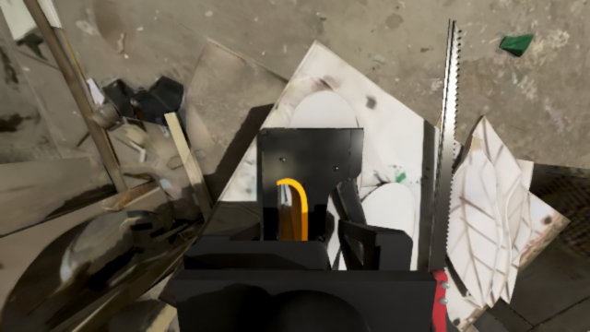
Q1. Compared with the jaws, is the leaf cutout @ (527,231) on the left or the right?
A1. I'm going with right.

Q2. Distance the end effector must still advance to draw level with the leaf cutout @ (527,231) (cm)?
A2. That'd be 1.3 cm.

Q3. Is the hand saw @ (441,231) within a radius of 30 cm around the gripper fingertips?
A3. yes

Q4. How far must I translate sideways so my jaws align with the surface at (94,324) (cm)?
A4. About 28.7 cm to the left, I think.

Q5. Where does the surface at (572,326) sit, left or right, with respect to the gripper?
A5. Right, as far as I can tell.

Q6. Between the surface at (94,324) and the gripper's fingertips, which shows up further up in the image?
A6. The gripper's fingertips are further up in the image.

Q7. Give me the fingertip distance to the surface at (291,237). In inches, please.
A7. It's 1.0 in.

